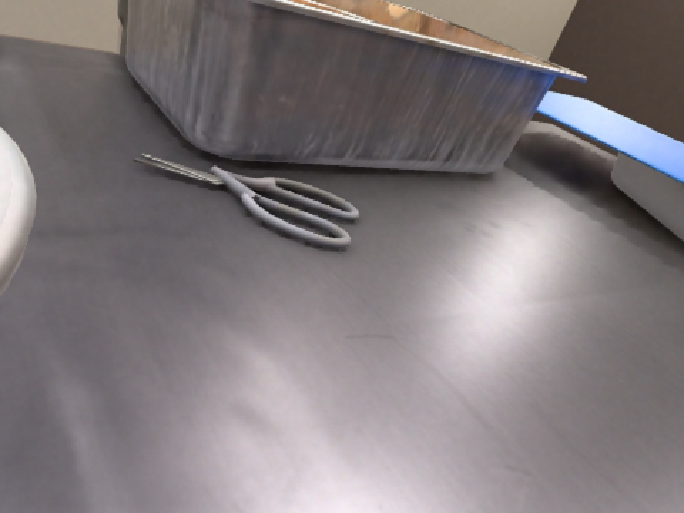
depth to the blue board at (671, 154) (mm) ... 872
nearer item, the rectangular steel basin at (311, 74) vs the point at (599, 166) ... rectangular steel basin at (311, 74)
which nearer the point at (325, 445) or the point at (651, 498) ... point at (325, 445)
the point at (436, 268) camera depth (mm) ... 471
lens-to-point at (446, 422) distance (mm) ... 310
